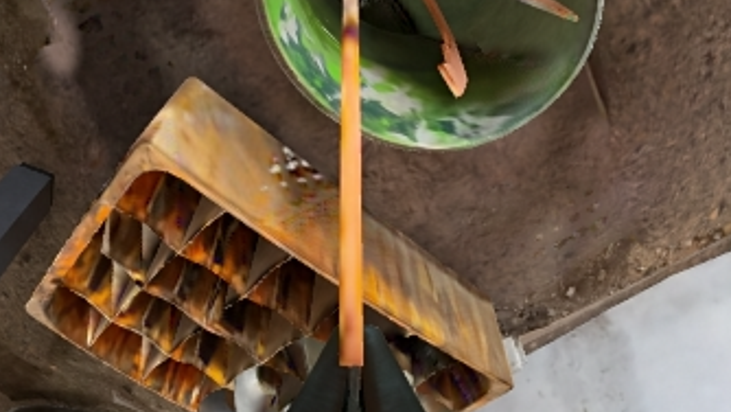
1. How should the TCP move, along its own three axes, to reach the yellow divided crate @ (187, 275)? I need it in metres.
left 0.136; down 0.199; forward 0.286
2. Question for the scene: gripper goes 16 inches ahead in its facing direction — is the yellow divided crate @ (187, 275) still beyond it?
No
